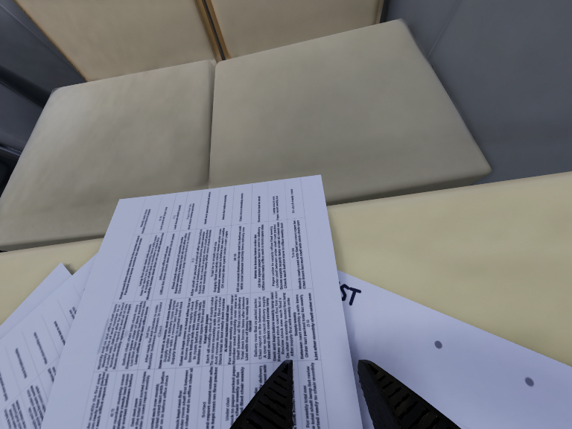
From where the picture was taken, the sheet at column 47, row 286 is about 0.167 m away.
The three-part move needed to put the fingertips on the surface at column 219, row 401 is 0.062 m left, 0.051 m down and 0.016 m forward.
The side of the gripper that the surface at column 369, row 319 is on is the right.
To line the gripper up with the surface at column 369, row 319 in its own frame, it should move 0.040 m right and 0.011 m down.
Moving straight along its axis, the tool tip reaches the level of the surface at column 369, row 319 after 0.039 m.
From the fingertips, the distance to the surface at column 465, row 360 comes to 0.102 m.
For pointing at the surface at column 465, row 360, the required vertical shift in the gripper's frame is down.
